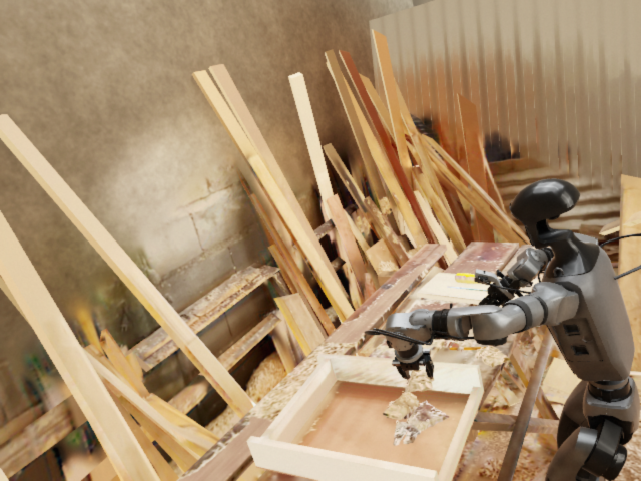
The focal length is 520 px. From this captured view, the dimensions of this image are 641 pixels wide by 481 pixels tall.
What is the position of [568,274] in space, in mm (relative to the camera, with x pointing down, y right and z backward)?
(72, 533, -1127)

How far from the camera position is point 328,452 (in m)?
1.111

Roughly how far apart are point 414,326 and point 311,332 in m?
1.424

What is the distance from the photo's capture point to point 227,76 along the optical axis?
2.360 meters

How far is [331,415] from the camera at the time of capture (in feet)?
4.407

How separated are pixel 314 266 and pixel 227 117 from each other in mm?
786

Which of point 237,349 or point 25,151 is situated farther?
point 237,349

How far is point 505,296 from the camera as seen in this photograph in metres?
1.389

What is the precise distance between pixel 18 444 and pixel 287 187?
4.775ft

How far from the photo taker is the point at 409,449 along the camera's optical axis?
1162mm

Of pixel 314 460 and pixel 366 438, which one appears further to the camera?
pixel 366 438

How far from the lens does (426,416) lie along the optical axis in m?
1.228

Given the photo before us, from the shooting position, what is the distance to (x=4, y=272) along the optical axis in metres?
1.440

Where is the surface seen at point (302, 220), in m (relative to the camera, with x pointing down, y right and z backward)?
(-0.093, -0.084, -2.504)

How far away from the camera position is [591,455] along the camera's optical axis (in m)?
1.194

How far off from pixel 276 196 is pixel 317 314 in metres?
0.606

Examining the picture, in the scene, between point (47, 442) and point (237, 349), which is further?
point (237, 349)
